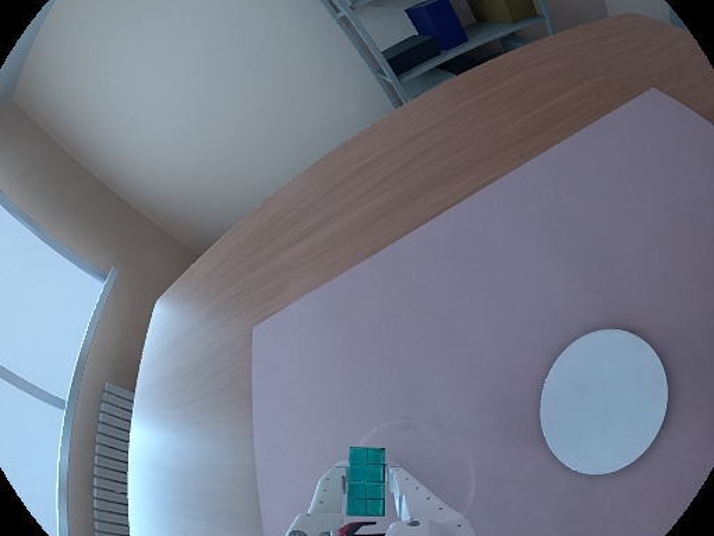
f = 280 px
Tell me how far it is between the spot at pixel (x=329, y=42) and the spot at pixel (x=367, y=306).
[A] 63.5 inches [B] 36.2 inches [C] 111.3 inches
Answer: [A]
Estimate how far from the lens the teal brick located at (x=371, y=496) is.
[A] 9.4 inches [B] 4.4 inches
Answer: [B]
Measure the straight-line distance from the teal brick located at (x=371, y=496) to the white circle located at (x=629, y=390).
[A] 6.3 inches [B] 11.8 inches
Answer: [A]
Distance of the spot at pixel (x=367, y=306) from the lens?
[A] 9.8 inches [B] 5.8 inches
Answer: [A]
